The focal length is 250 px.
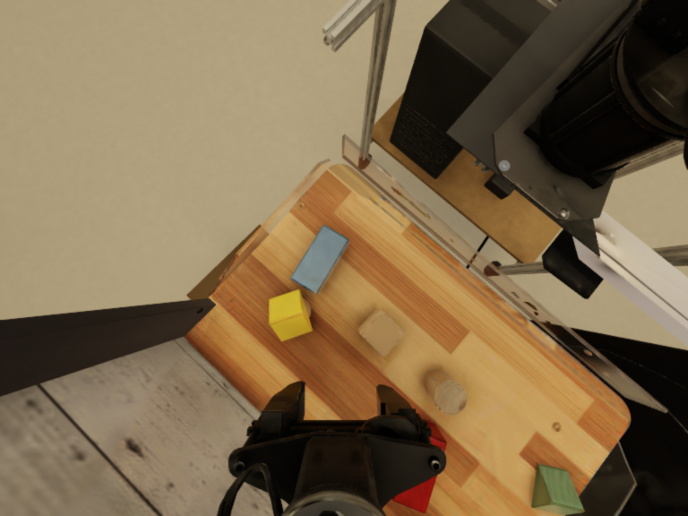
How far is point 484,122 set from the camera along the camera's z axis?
25.0 cm

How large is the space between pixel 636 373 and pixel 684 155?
13.99 inches

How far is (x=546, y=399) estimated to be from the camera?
0.810 feet

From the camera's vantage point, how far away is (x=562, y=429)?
24.4cm

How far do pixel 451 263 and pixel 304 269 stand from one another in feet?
0.496

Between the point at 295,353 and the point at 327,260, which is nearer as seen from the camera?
the point at 327,260

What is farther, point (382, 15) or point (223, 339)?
point (382, 15)

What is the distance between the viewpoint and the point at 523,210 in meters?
0.642

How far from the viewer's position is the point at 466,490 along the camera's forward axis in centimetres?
23.9

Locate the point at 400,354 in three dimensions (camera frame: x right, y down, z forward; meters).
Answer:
(0.057, 0.097, 0.252)

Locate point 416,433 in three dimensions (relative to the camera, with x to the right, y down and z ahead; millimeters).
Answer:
(36, 88, 127)

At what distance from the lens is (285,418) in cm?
13.6

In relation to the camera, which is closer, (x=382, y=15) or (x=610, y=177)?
(x=610, y=177)

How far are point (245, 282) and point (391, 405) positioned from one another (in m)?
0.182

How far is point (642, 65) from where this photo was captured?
0.158 m

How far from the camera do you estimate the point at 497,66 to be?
1.166ft

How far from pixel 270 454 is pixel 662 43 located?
1.081 feet

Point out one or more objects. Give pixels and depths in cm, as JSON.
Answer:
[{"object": "wooden cube", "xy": [385, 327], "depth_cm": 22.6}, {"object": "green triangular block", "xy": [556, 496], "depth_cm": 22.2}, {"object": "blue rectangular block", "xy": [324, 251], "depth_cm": 23.3}, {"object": "yellow block", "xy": [281, 313], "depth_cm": 21.0}, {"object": "cylinder", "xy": [453, 400], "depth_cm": 21.8}]
